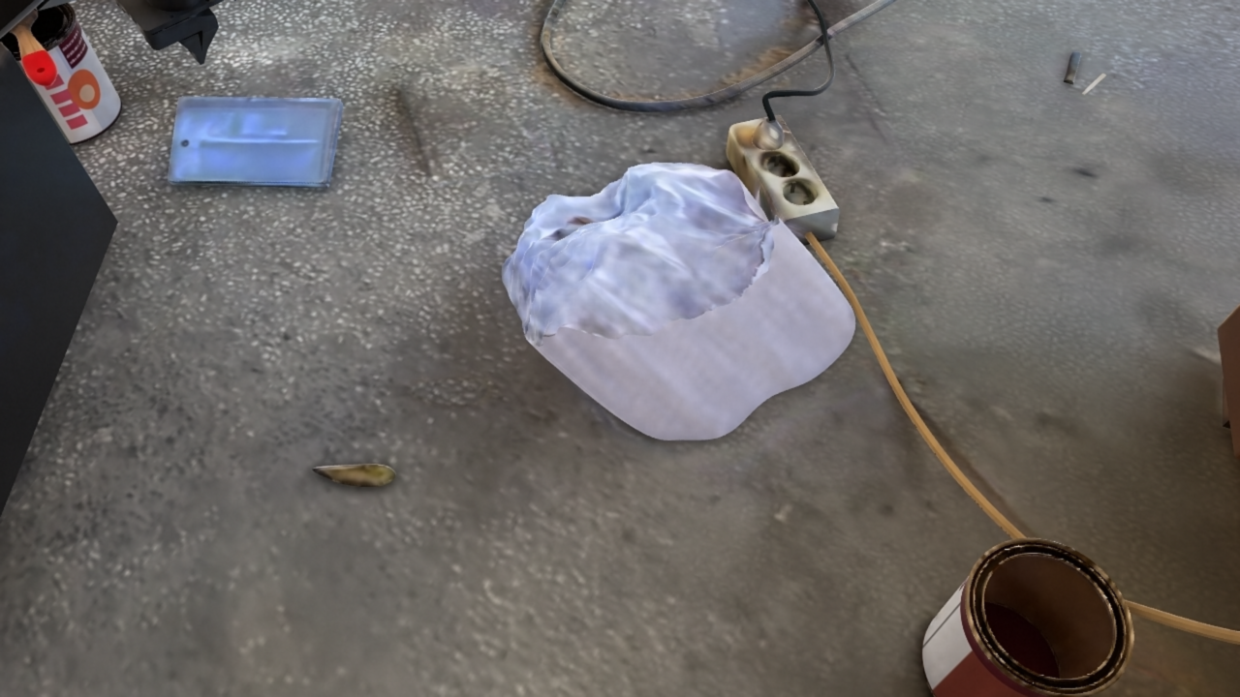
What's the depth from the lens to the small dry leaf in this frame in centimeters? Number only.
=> 84.0
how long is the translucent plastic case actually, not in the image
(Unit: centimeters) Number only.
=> 18.2
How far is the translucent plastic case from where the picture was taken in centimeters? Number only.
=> 105.2
